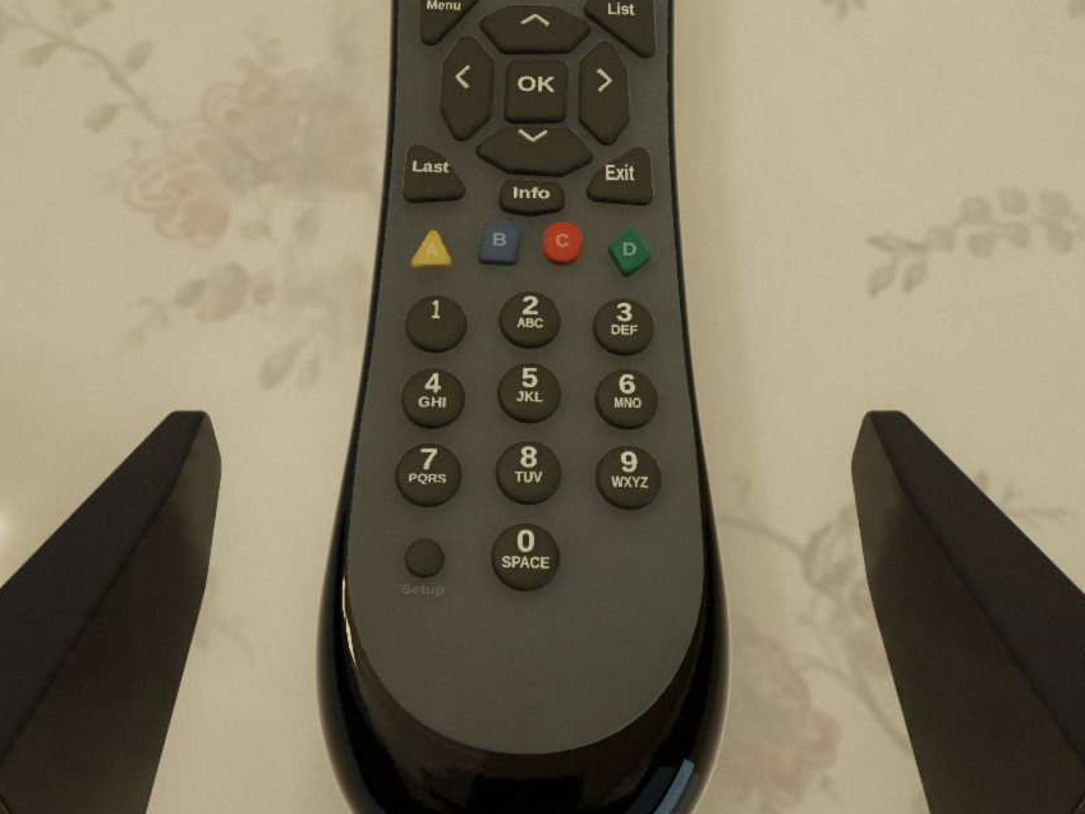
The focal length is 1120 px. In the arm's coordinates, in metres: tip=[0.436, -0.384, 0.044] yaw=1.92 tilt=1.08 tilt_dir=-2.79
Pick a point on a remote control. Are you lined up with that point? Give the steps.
Remote control: pixel (548, 187)
Where the gripper would land if lowered straight down: (535, 456)
Gap right in the picture ≈ 0.002 m
Gap up in the picture ≈ 0.041 m
Picture right, in the arm's axes = (cos(yaw), sin(yaw)) = (cos(1.92), sin(1.92)) = (-0.342, 0.940)
Picture up, in the arm's axes = (-sin(yaw), cos(yaw)) = (-0.940, -0.342)
Move = gap right × picture right + gap up × picture up = 0.002 × (-0.342, 0.940) + 0.041 × (-0.940, -0.342) = (-0.039, -0.012) m
New position = tip + move = (0.436, -0.384) + (-0.039, -0.012) = (0.397, -0.396) m
Length of the move = √((-0.039)² + (-0.012)²) = 0.041 m
Lined up (within 0.02 m)? 0.041 ≥ 0.02, so no
